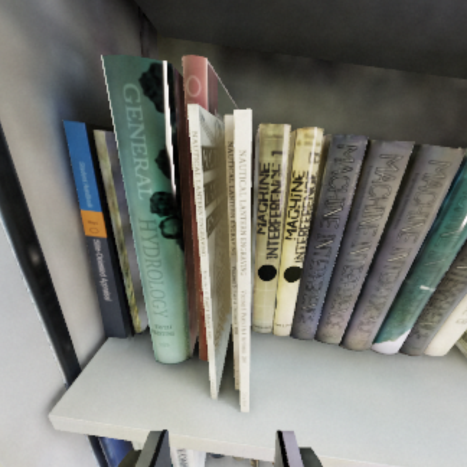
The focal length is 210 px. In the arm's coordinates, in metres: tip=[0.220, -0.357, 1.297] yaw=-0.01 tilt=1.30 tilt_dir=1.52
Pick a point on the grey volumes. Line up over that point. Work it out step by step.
Grey volumes: at (401, 225)
Going straight down, the gripper lands: below the image
Error right in the image ≈ 0.172 m
Error up in the image ≈ 0.171 m
Image right, in the arm's axes = (cos(yaw), sin(yaw)) = (cos(-0.01), sin(-0.01)) = (1.000, -0.010)
Image up, in the arm's axes = (-sin(yaw), cos(yaw)) = (0.010, 1.000)
Move = error right × image right + error up × image up = 0.172 × (1.000, -0.010) + 0.171 × (0.010, 1.000) = (0.174, 0.169) m
Target = tip + move = (0.220, -0.357) + (0.174, 0.169) = (0.394, -0.188) m
Distance to move = √(0.174² + 0.169²) = 0.243 m
Lined up before moving (within 0.02 m)? 0.243 ≥ 0.02, so no
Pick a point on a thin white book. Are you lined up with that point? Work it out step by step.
Thin white book: at (244, 159)
Going straight down, the gripper lands: below the image
Error right in the image ≈ -0.002 m
Error up in the image ≈ 0.078 m
Image right, in the arm's axes = (cos(yaw), sin(yaw)) = (cos(-0.01), sin(-0.01)) = (1.000, -0.010)
Image up, in the arm's axes = (-sin(yaw), cos(yaw)) = (0.010, 1.000)
Move = error right × image right + error up × image up = -0.002 × (1.000, -0.010) + 0.078 × (0.010, 1.000) = (-0.001, 0.078) m
Target = tip + move = (0.220, -0.357) + (-0.001, 0.078) = (0.219, -0.279) m
Distance to move = √((-0.001)² + 0.078²) = 0.078 m
Lined up (within 0.02 m)? 0.078 ≥ 0.02, so no
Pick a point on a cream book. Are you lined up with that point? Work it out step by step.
Cream book: at (274, 189)
Going straight down, the gripper lands: below the image
Error right in the image ≈ 0.037 m
Error up in the image ≈ 0.184 m
Image right, in the arm's axes = (cos(yaw), sin(yaw)) = (cos(-0.01), sin(-0.01)) = (1.000, -0.010)
Image up, in the arm's axes = (-sin(yaw), cos(yaw)) = (0.010, 1.000)
Move = error right × image right + error up × image up = 0.037 × (1.000, -0.010) + 0.184 × (0.010, 1.000) = (0.039, 0.184) m
Target = tip + move = (0.220, -0.357) + (0.039, 0.184) = (0.259, -0.173) m
Distance to move = √(0.039² + 0.184²) = 0.188 m
Lined up (within 0.02 m)? 0.188 ≥ 0.02, so no
